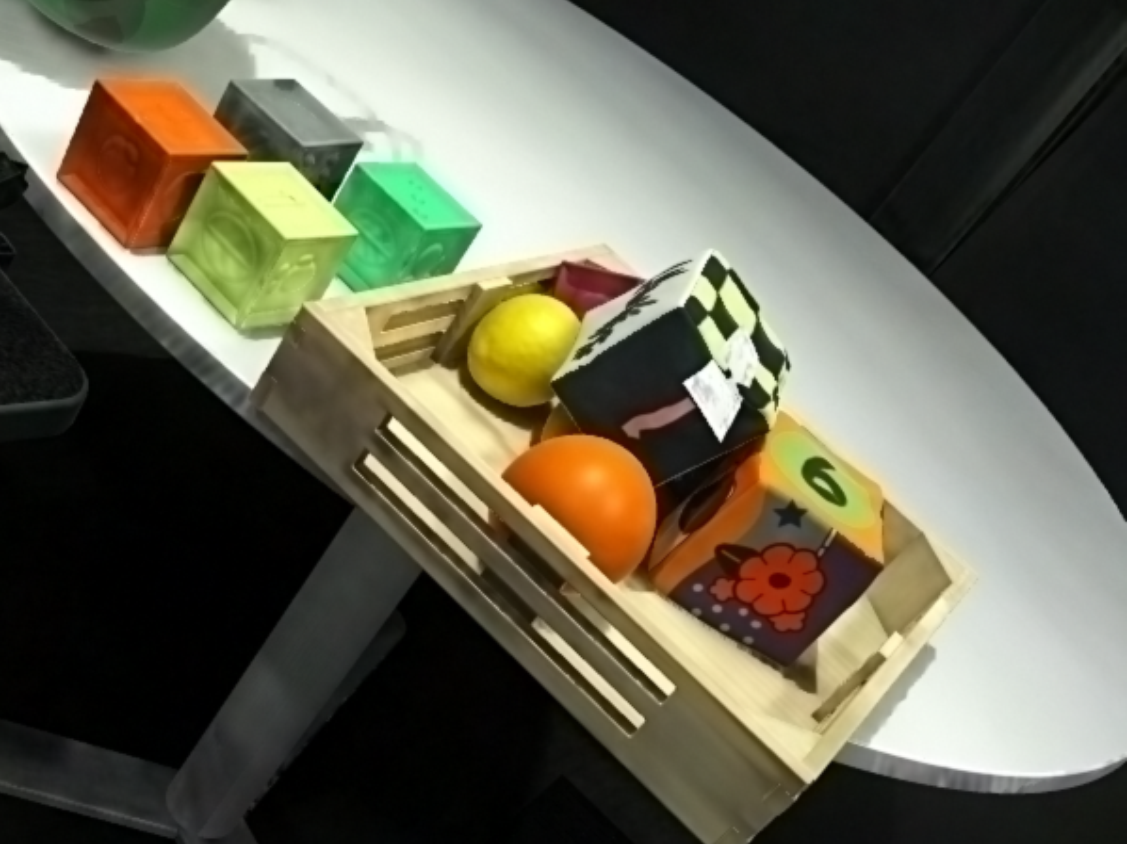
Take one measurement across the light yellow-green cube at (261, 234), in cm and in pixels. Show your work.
Real span: about 7.6 cm
Opposite edges: (201, 295), (312, 184)
Span in pixels = sqrt((312 - 201)^2 + (295 - 184)^2) = 157 px
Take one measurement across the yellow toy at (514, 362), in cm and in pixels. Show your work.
Real span: about 5.5 cm
Opposite edges: (501, 401), (539, 294)
Span in pixels = sqrt((539 - 501)^2 + (401 - 294)^2) = 114 px
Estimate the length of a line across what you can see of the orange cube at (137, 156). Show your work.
Real span: about 7.4 cm
Opposite edges: (86, 210), (194, 99)
Span in pixels = sqrt((194 - 86)^2 + (210 - 99)^2) = 155 px
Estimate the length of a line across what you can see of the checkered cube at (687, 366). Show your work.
Real span: about 10.1 cm
Opposite edges: (578, 427), (764, 324)
Span in pixels = sqrt((764 - 578)^2 + (427 - 324)^2) = 213 px
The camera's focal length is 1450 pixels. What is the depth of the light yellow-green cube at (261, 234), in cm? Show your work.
Distance = focal length * real span / span in pixels = 1450 * 7.6 / 157 = 70.2 cm
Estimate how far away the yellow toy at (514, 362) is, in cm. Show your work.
Distance = focal length * real span / span in pixels = 1450 * 5.5 / 114 = 70.0 cm
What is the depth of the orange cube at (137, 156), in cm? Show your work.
Distance = focal length * real span / span in pixels = 1450 * 7.4 / 155 = 69.2 cm
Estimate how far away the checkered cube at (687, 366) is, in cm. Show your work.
Distance = focal length * real span / span in pixels = 1450 * 10.1 / 213 = 68.8 cm
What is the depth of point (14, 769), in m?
1.37
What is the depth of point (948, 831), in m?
1.69
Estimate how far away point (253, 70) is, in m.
0.89
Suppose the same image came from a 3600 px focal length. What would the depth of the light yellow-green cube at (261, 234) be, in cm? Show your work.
Distance = focal length * real span / span in pixels = 3600 * 7.6 / 157 = 174.3 cm
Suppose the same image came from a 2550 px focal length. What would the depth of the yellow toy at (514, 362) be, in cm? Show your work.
Distance = focal length * real span / span in pixels = 2550 * 5.5 / 114 = 123.0 cm
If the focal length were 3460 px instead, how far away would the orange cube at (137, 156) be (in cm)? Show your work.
Distance = focal length * real span / span in pixels = 3460 * 7.4 / 155 = 165.2 cm
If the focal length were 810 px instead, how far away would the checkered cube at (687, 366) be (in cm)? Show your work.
Distance = focal length * real span / span in pixels = 810 * 10.1 / 213 = 38.4 cm
